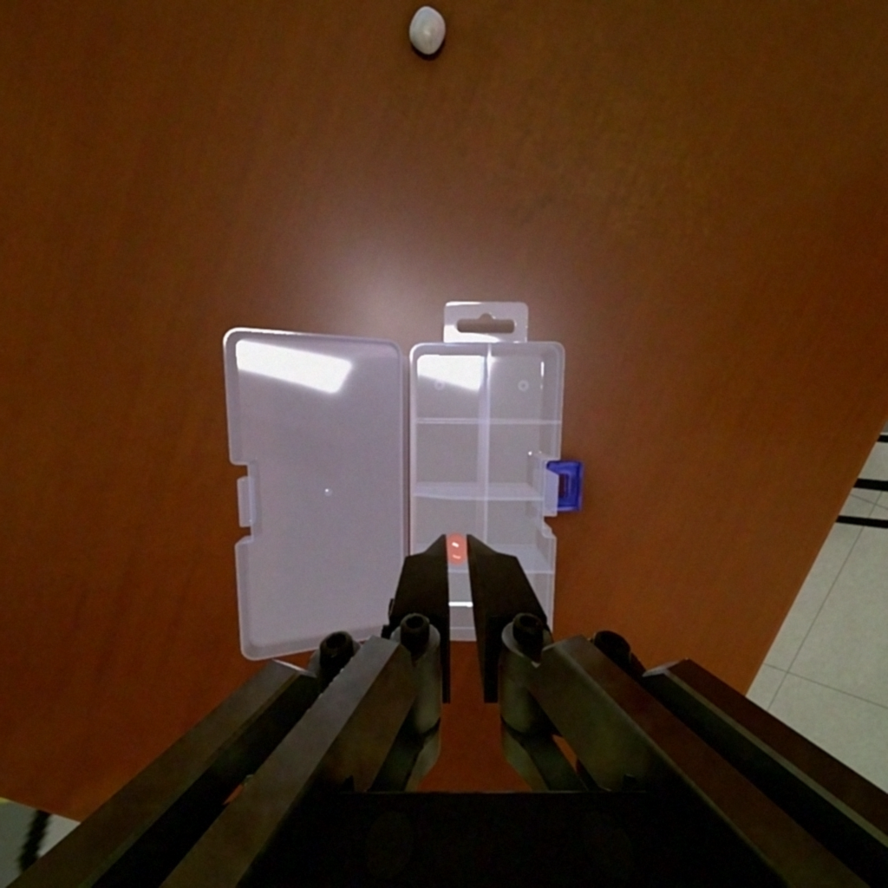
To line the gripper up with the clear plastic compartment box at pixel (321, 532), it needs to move 61 millimetres left.
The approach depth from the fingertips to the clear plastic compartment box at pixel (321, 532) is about 11 millimetres.
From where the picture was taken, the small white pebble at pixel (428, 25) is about 130 millimetres away.
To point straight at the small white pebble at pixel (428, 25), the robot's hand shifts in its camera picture up.
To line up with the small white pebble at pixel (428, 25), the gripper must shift left.
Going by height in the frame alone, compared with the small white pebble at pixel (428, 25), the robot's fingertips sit lower.
